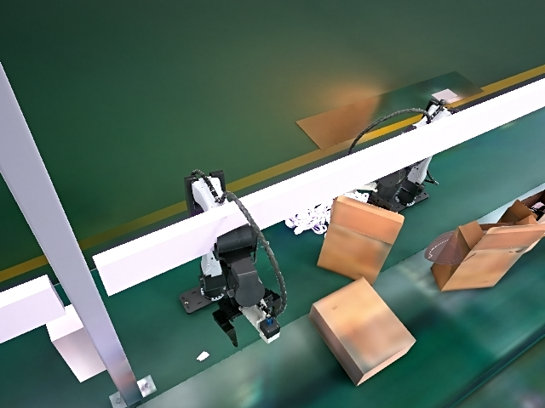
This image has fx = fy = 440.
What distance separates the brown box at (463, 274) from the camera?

Approximately 136 centimeters.

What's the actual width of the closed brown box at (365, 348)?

Approximately 21 centimeters.

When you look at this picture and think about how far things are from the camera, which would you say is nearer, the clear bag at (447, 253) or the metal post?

The metal post.

